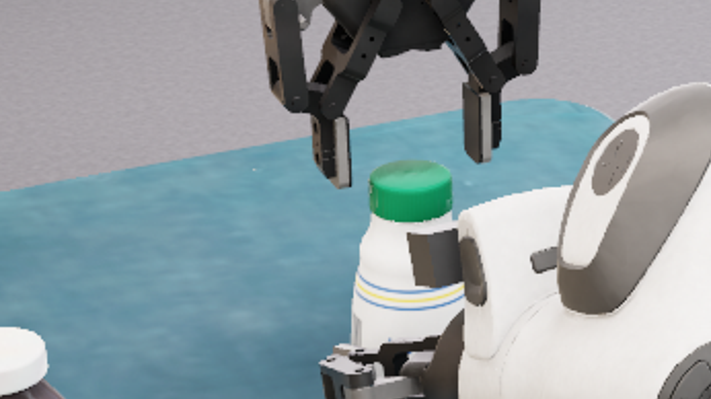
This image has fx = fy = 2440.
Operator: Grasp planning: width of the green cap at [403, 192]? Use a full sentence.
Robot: For the green cap at [403, 192], the width is 42 millimetres.
